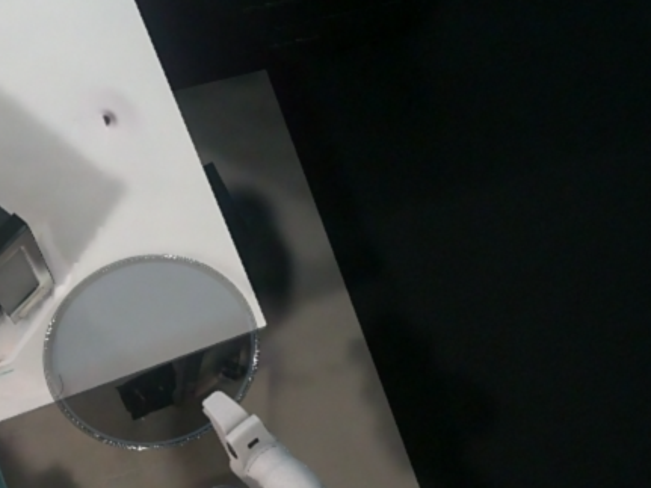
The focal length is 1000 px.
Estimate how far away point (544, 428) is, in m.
2.743
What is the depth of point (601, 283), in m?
2.872
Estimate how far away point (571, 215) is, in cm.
289.6
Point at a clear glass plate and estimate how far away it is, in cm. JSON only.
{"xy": [171, 346], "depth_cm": 177.5}
